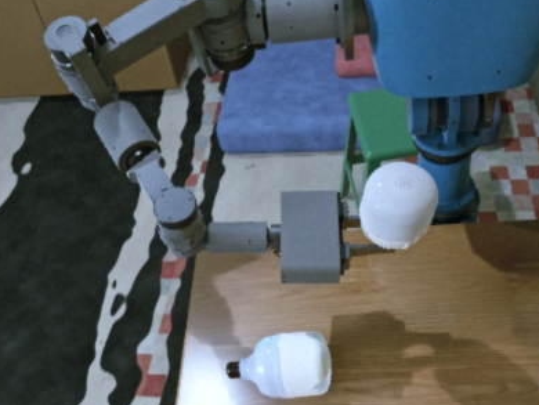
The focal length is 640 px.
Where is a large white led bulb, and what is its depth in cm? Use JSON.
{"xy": [384, 199], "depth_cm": 80.0}
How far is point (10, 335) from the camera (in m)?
2.133
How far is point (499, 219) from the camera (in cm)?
213.2
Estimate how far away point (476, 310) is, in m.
1.020
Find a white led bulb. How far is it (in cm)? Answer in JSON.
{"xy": [308, 368], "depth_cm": 89.9}
